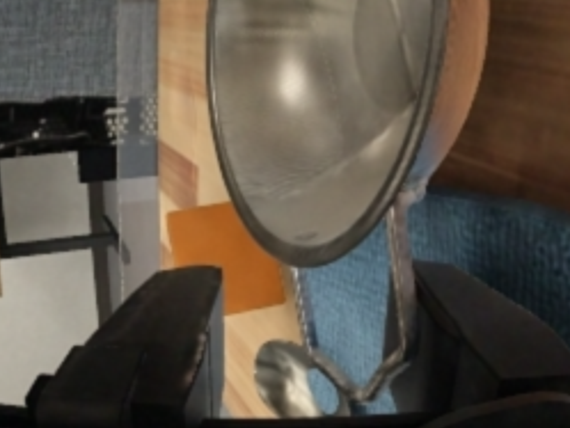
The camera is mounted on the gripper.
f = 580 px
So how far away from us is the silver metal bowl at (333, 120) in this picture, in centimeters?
About 14.1 centimeters.
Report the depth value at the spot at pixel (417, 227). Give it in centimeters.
About 11.8 centimeters.
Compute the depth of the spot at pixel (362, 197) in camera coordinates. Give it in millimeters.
About 121 millimeters.
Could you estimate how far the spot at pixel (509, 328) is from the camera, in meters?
About 0.069 meters.
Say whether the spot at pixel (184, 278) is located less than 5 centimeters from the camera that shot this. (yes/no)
No.
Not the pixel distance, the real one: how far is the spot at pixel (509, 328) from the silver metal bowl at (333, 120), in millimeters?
About 83 millimeters.
